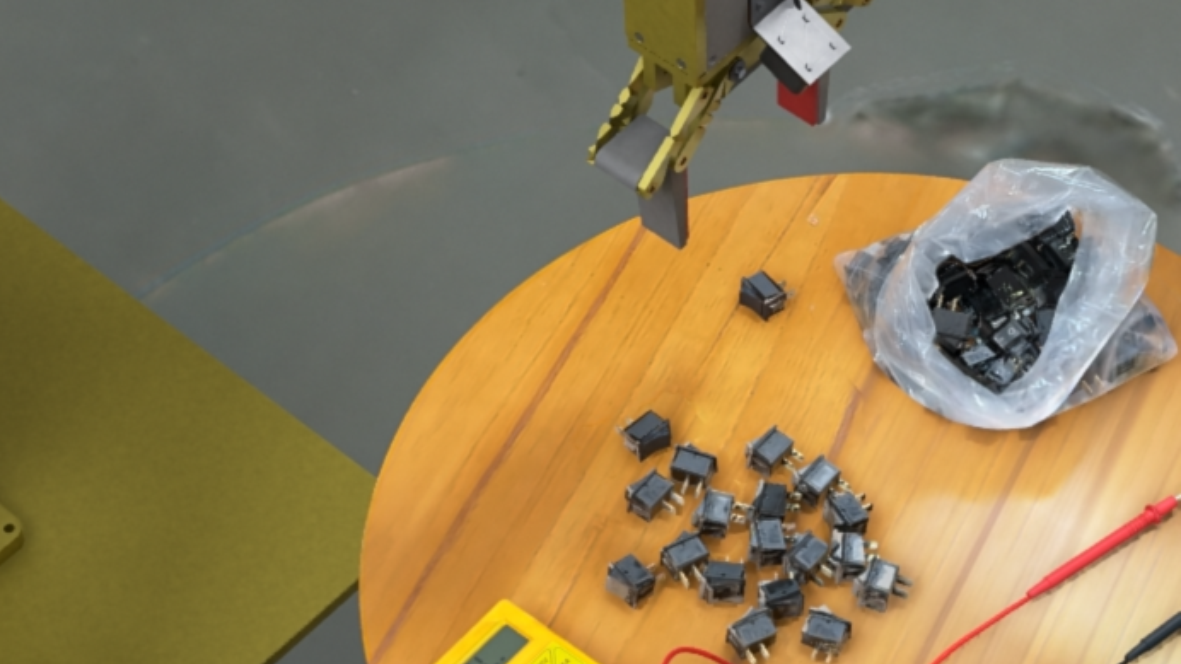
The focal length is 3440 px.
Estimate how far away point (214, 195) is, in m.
2.52
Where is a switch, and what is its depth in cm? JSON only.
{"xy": [753, 292], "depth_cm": 169.8}
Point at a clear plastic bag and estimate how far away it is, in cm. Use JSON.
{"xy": [1093, 325], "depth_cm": 161.3}
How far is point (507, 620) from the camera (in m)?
1.57
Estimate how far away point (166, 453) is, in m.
2.01
